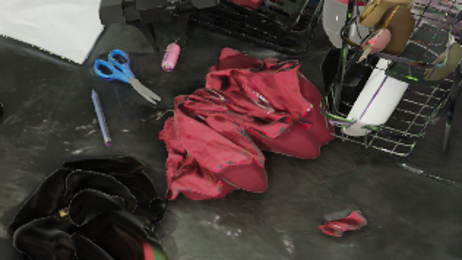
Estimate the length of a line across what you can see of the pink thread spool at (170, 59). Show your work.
True size ≈ 4.9 cm
Endpoints: (168, 71), (173, 42)
Size in the image = √((173 - 168)² + (71 - 42)²) = 29 px
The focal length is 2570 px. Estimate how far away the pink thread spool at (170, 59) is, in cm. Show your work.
Distance = focal length · true size / size in the image = 2570 · 4.9 / 29 = 434.2 cm
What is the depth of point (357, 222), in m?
3.819
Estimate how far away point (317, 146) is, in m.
3.908
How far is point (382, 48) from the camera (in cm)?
377.2
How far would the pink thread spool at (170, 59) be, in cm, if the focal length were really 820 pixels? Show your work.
Distance = focal length · true size / size in the image = 820 · 4.9 / 29 = 138.6 cm
